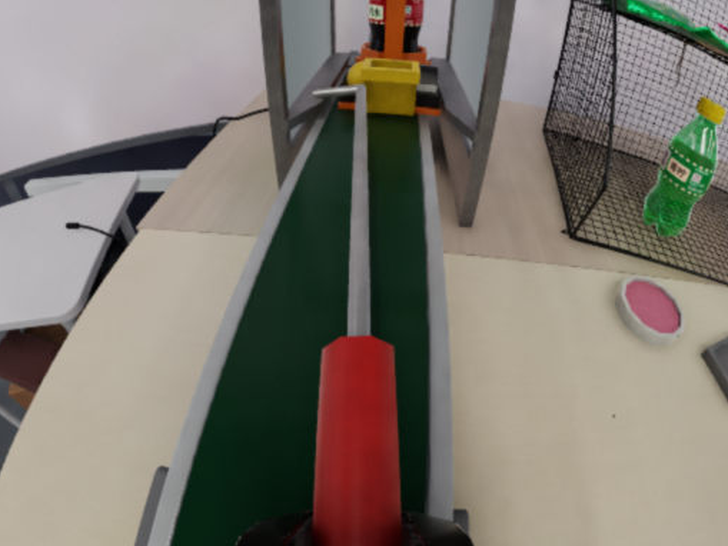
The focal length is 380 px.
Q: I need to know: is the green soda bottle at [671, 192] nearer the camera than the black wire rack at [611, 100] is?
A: nope
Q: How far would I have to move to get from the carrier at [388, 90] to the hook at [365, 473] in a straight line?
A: roughly 29.8 centimeters
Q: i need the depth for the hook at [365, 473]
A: roughly 6.8 centimeters
